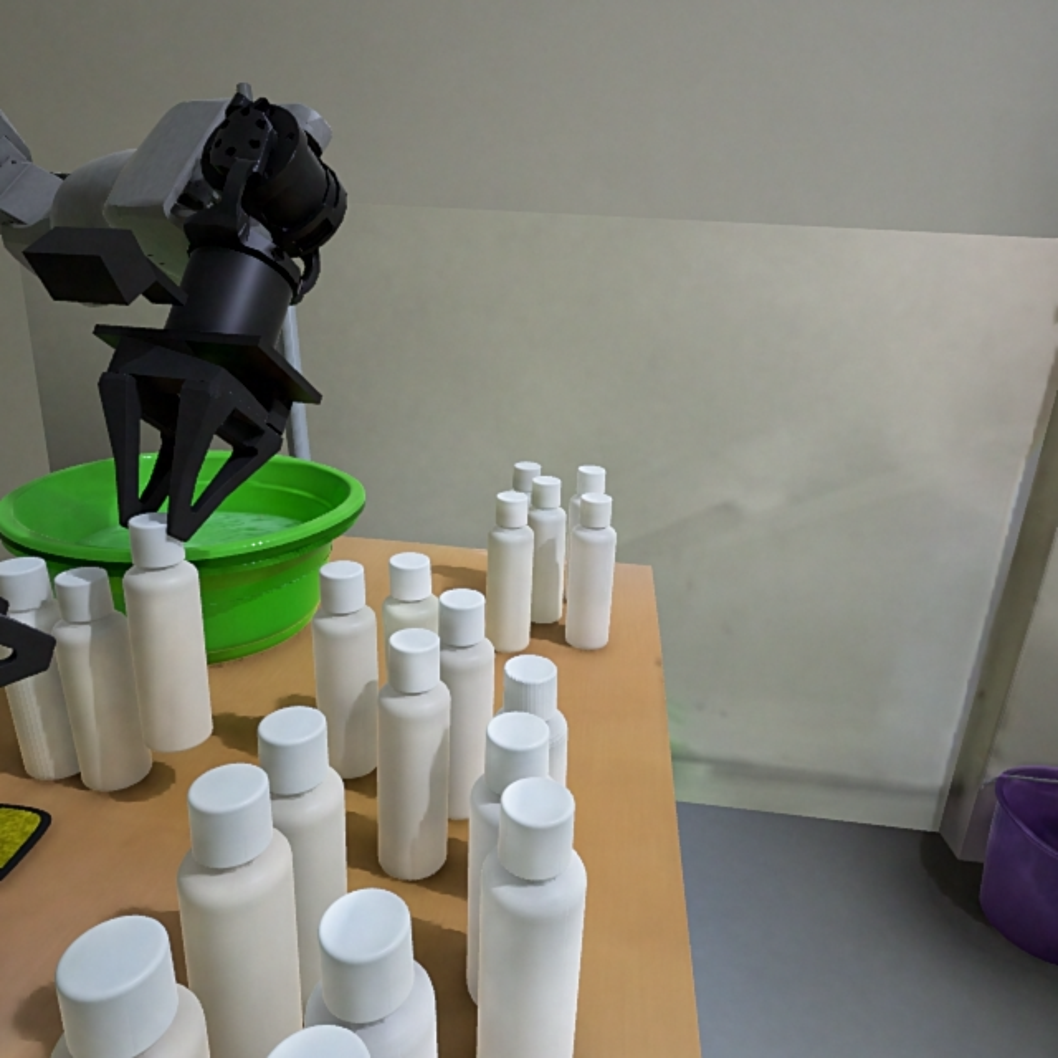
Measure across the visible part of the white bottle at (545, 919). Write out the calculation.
Actual size ≈ 3.6 cm
Edge pixels: (479, 916), (583, 921)
Size in the image = √((583 - 479)² + (921 - 916)²) = 104 px
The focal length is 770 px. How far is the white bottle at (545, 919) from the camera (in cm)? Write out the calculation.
Depth = focal length × actual size / size in the image = 770 × 3.6 / 104 = 26.7 cm
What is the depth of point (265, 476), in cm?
74.5
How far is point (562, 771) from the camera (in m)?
0.36
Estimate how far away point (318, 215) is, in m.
0.45
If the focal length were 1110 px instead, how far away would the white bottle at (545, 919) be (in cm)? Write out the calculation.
Depth = focal length × actual size / size in the image = 1110 × 3.6 / 104 = 38.4 cm
